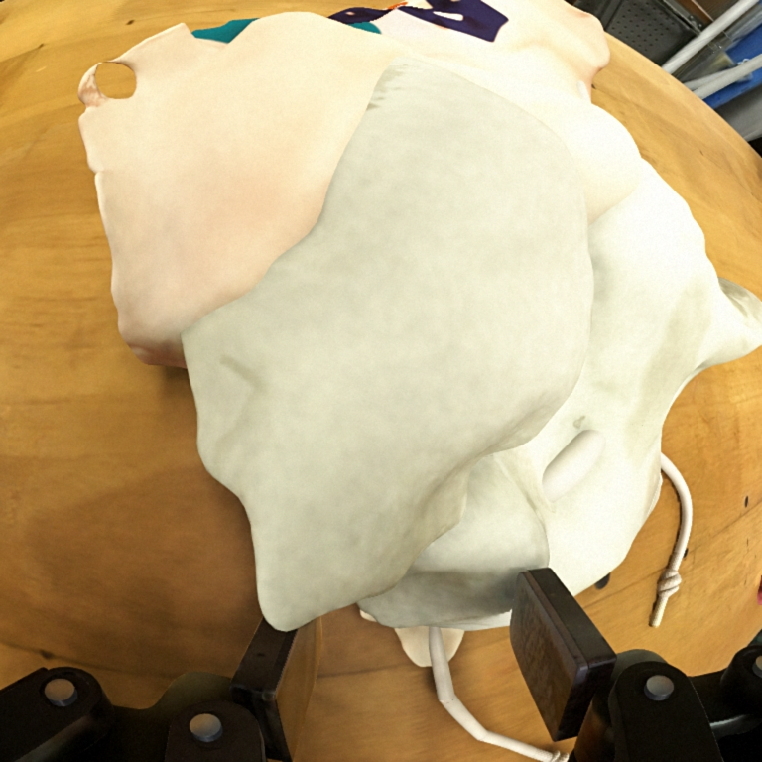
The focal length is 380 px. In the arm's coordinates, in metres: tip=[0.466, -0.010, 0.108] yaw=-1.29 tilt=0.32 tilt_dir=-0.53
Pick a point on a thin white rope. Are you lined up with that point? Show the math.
Thin white rope: pixel (465, 717)
Where the gripper would land: (402, 582)
Gap right in the picture ≈ 0.029 m
Gap up in the picture ≈ -0.068 m
Picture right, in the arm's axes = (cos(yaw), sin(yaw)) = (cos(-1.29), sin(-1.29)) = (0.277, -0.961)
Picture up, in the arm's axes = (-sin(yaw), cos(yaw)) = (0.961, 0.277)
Move = gap right × picture right + gap up × picture up = 0.029 × (0.277, -0.961) + (-0.068) × (0.961, 0.277) = (-0.057, -0.047) m
Target = tip + move = (0.466, -0.010) + (-0.057, -0.047) = (0.409, -0.057) m
Distance to move = √((-0.057)² + (-0.047)²) = 0.074 m
Lined up (within 0.02 m)? 0.074 ≥ 0.02, so no
